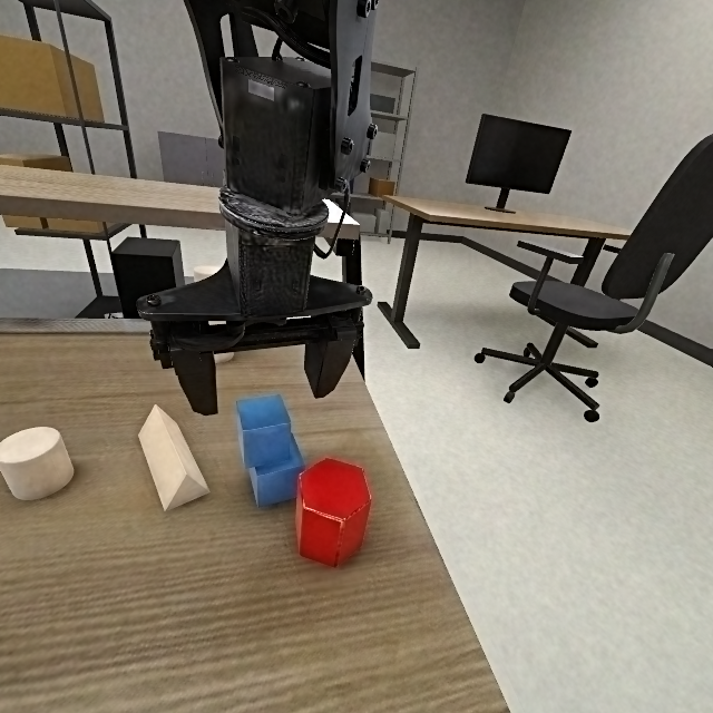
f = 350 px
I'd like the distance from the camera to point (391, 661). (Unit: cm) Approx. 15.9 centimeters.
How far is the blue cube located at (272, 426) to the short wooden cylinder located at (31, 465)? (Unit: cm) Approx. 13.3 centimeters.
Work out how far point (191, 543) is from the camera's viewpoint. (Unit: cm) Approx. 19.4 centimeters.
Assess if the wooden triangular prism located at (157, 433) is at a larger distance from the camera than the short wooden cylinder located at (31, 465). (Y/N) Y.
How far off is the blue cube located at (272, 426) from whoever took this picture? (Unit: cm) Approx. 19.8 centimeters.
Find the distance between point (396, 553) and the camera. (Unit: cm) Approx. 20.3 centimeters.
